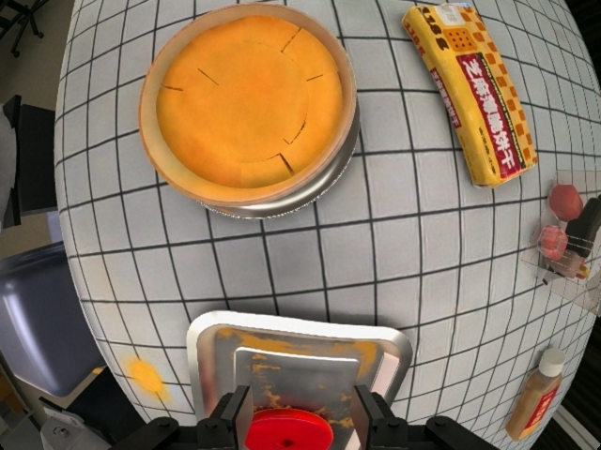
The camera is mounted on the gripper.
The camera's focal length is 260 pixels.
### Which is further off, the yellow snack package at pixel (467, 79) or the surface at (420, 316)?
The surface at (420, 316), I'd say.

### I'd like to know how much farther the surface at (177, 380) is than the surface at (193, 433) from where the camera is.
Roughly 132 mm.

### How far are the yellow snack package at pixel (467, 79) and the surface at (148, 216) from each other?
~263 mm

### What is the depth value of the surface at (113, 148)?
I'd estimate 168 mm.

